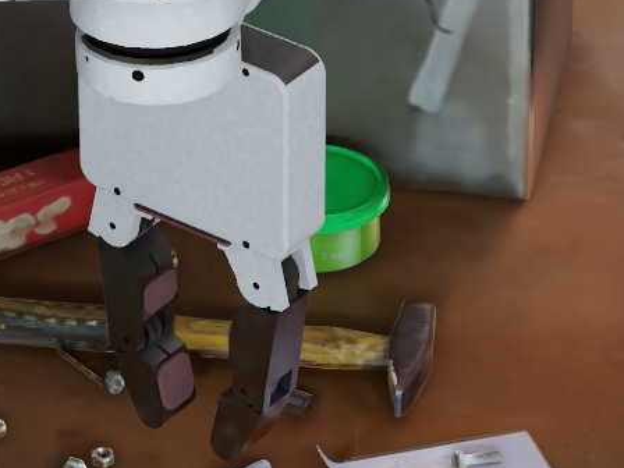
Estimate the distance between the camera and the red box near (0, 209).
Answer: 3.45 metres
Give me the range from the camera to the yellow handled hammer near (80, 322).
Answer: 3.36 metres
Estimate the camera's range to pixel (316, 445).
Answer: 3.26 metres
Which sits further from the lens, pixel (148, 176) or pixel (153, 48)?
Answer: pixel (148, 176)
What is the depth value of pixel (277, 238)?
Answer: 3.09 metres
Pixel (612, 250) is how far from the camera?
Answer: 3.48 metres
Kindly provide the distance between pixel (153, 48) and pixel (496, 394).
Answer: 0.73 metres
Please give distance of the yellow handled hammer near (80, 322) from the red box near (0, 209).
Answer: 0.12 metres
